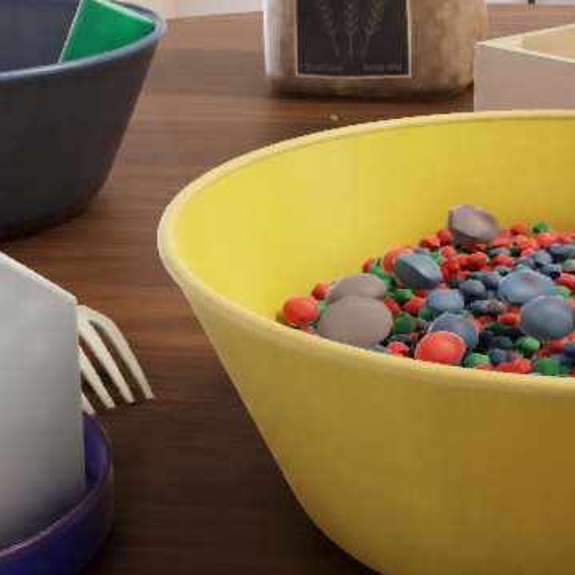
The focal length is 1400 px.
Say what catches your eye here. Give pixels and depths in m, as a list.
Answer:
- jar (392, 7): 0.664 m

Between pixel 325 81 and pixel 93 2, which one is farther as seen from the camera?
pixel 325 81

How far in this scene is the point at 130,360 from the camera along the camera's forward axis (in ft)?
1.248

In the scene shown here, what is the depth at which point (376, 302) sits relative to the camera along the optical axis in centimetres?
30.5

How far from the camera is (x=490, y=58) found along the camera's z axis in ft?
1.624

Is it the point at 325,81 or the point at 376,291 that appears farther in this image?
the point at 325,81

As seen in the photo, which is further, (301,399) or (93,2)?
(93,2)

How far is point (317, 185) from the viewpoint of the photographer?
0.361 meters

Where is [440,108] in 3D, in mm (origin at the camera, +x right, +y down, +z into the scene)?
(72, -85, 665)

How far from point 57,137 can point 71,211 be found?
44 millimetres

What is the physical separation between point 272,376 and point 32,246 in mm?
255

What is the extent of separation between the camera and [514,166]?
0.379 m

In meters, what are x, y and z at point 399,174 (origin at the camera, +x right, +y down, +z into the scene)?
(0.030, -0.030, 0.373)

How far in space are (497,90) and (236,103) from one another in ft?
0.705

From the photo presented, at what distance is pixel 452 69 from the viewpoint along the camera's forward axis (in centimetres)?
67.3

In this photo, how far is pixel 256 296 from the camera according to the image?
33.5 centimetres

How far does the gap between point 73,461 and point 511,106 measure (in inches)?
9.88

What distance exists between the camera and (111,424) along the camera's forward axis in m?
0.361
